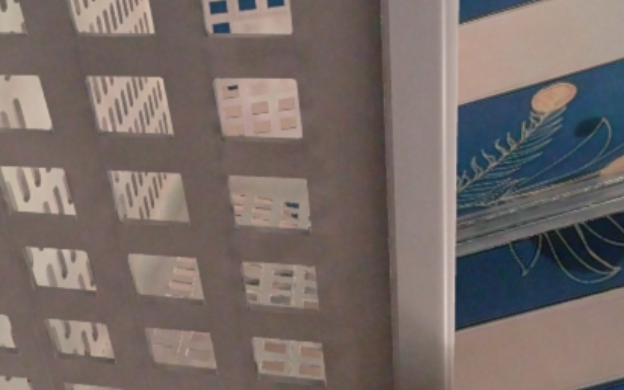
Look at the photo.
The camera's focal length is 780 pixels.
Query: Checking: how far is the white basket at pixel <355, 56> from my camera right now? Use m. Format: JSON
Result: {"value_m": 0.073}
Query: Along the viewing direction, how far away is the surface at <482, 74>? Use m. Format: JSON
Result: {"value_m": 0.766}
Query: Along the viewing direction, how far away is the surface at <98, 241>? Use m. Format: JSON
Result: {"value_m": 0.091}
